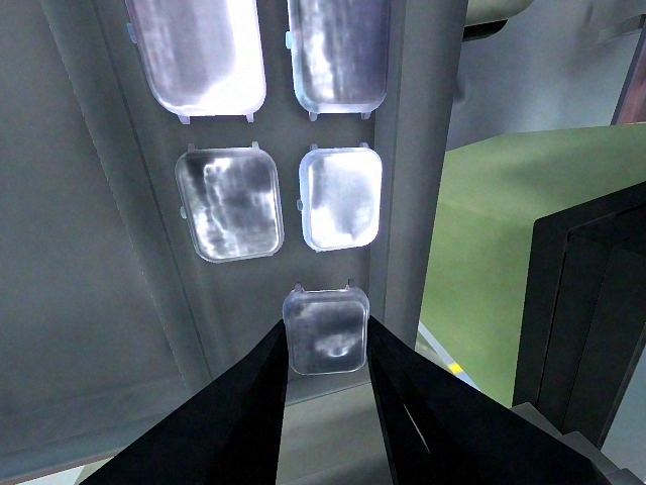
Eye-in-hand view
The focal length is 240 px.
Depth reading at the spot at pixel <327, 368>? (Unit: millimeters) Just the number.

109

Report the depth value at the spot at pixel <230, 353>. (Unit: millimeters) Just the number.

131

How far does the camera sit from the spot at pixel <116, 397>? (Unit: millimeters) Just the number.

120

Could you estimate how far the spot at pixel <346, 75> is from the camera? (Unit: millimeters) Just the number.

86

